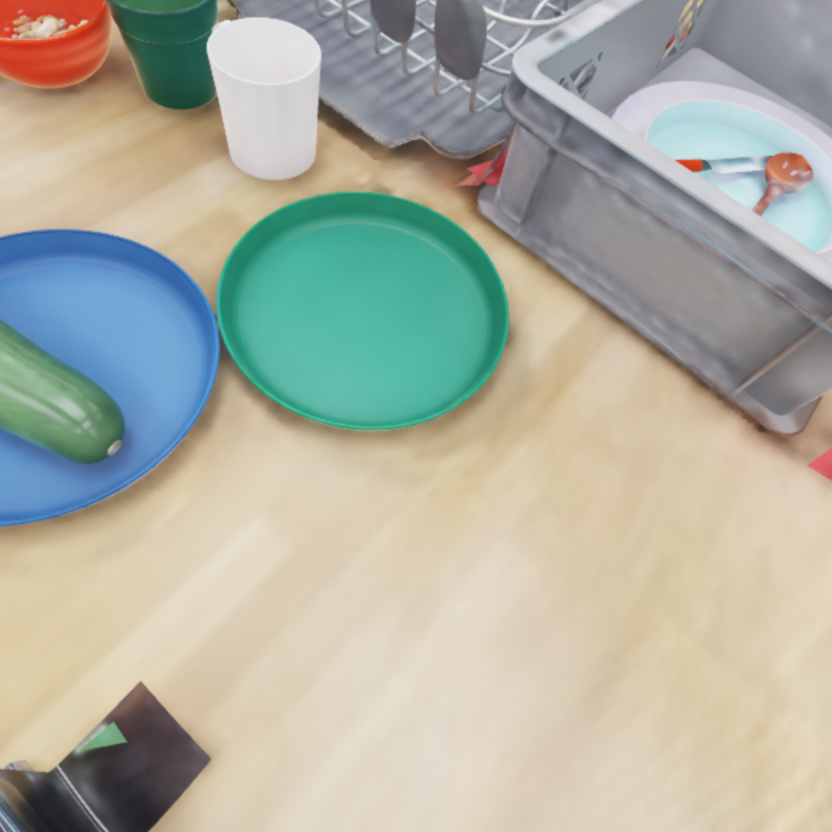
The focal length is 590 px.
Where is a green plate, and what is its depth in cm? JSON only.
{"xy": [387, 314], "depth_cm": 39.4}
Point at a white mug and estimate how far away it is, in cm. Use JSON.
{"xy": [262, 87], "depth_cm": 37.0}
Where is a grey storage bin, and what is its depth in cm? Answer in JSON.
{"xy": [718, 316], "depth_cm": 38.1}
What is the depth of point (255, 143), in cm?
41.0
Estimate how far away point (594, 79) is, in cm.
45.8
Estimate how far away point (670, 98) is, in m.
0.55
